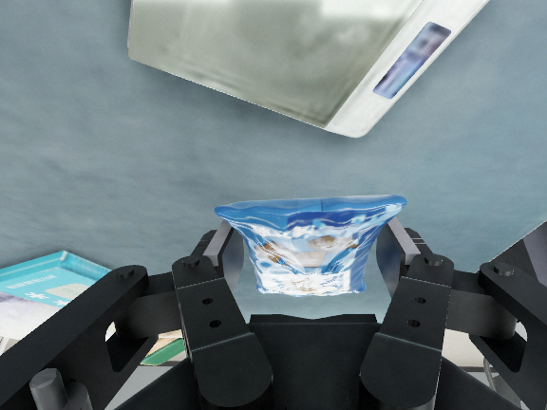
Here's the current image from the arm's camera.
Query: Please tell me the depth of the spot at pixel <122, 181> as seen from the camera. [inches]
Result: As far as I can tell, the spot at pixel <122, 181> is 10.7 inches from the camera.
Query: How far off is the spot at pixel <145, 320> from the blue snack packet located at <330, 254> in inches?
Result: From the blue snack packet located at <330, 254> to the spot at pixel <145, 320> it is 2.8 inches.
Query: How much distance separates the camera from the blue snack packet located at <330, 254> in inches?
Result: The depth of the blue snack packet located at <330, 254> is 5.6 inches.
